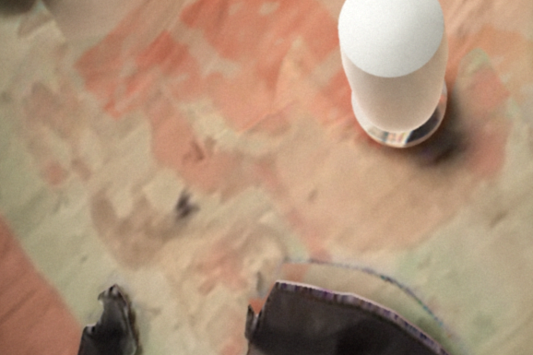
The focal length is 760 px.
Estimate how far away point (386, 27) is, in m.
0.155
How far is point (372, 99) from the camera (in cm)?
17.8
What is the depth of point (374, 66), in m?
0.157
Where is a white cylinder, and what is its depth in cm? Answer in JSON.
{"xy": [394, 41], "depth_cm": 15.4}
